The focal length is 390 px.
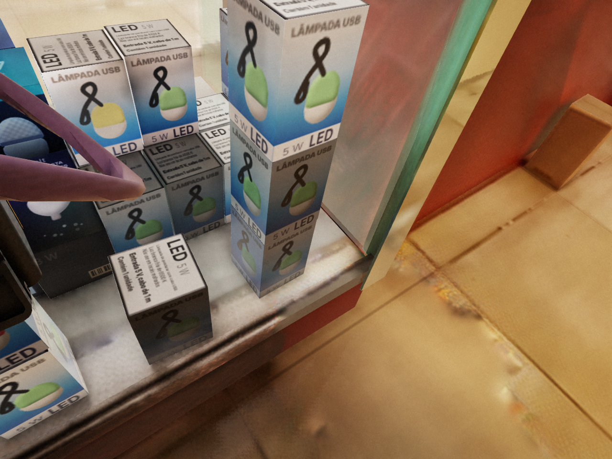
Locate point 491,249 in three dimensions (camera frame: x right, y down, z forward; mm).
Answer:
(303, 33, 633)

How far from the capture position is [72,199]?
58 mm

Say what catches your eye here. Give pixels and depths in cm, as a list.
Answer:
- small brown box (562, 149): 71.9 cm
- led bulb box (100, 82): 32.3 cm

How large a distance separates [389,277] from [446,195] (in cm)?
18.8

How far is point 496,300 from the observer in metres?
0.570

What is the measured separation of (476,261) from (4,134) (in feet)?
2.069

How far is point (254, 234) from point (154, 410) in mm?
190

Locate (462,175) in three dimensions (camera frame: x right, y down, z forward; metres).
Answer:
(0.252, -0.088, 0.627)

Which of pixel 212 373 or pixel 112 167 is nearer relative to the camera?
pixel 112 167

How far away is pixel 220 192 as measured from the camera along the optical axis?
419mm

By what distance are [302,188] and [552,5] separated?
352 mm

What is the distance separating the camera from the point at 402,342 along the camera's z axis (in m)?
0.507

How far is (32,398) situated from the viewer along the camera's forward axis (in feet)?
0.929

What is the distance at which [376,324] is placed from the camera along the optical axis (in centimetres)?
51.8

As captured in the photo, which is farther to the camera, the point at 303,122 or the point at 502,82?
the point at 502,82

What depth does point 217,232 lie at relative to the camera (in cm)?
45.7

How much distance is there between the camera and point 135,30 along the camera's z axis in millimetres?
353

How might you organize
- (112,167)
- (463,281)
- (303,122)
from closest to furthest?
(112,167) → (303,122) → (463,281)
